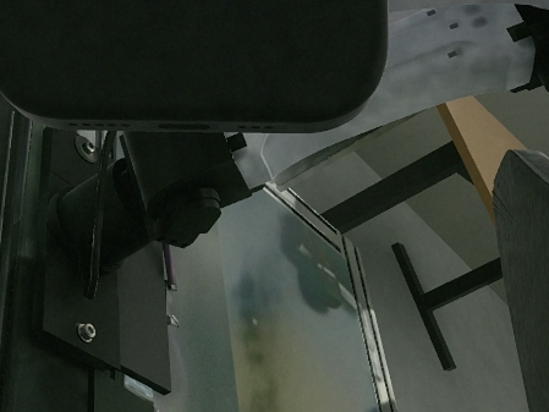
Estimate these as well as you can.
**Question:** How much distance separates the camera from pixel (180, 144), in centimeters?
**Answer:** 54.8cm

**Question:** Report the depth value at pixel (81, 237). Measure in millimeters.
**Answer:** 599mm

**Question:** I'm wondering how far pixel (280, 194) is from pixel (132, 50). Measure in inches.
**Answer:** 34.5in

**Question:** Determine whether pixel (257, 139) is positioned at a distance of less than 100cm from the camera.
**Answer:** Yes

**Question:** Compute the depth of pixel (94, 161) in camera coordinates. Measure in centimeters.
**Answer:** 69.2cm

